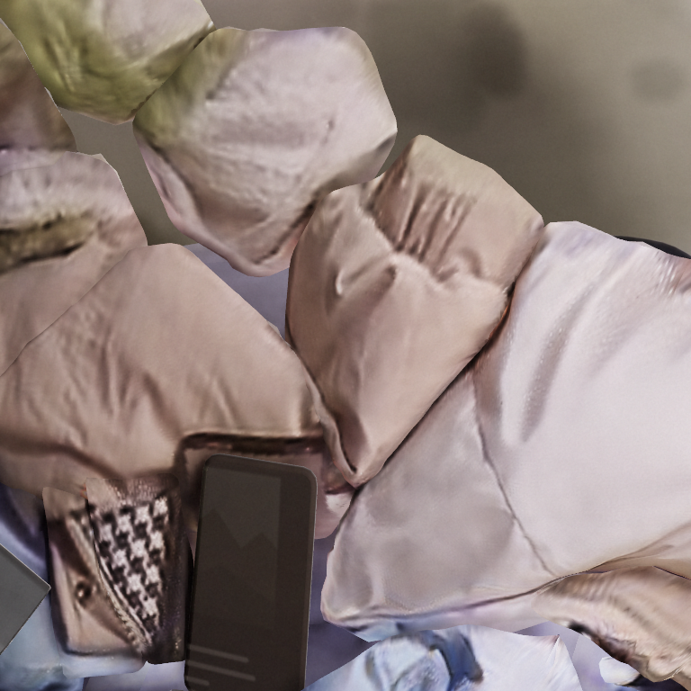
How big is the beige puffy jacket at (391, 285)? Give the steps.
Actual size: about 13.5 cm
Endpoints: (307, 387), (490, 168)
Apparent size = sqrt((490 - 307)^2 + (387 - 168)^2) = 285 px
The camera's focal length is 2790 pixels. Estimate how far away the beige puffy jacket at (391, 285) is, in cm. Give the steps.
Depth = focal length * actual size / apparent size = 2790 * 13.5 / 285 = 132.2 cm
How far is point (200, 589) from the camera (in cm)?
131.1
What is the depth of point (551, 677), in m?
1.260
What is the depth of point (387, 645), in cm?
127.3
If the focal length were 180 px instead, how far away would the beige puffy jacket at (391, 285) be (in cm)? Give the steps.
Depth = focal length * actual size / apparent size = 180 * 13.5 / 285 = 8.5 cm
